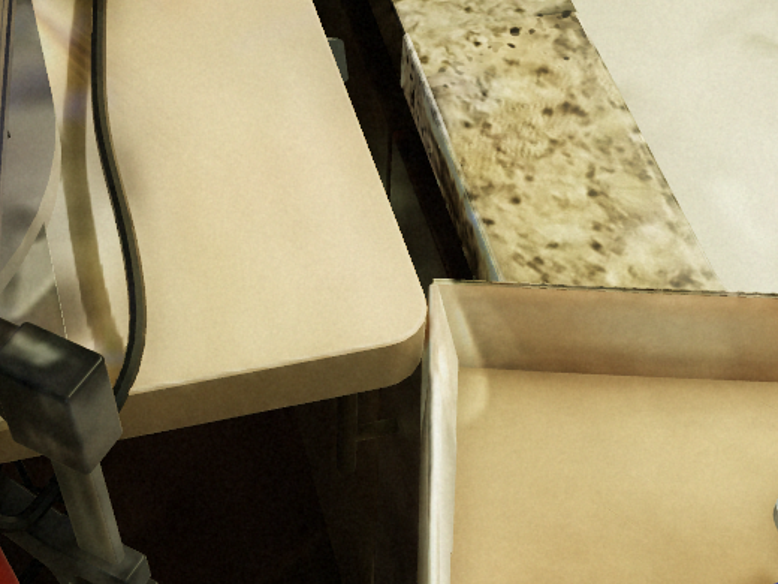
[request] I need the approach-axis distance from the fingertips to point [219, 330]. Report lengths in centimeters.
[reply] 31.9 centimeters
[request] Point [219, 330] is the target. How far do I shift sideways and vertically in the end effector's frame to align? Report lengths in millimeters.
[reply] Left: 81 millimeters / down: 49 millimeters
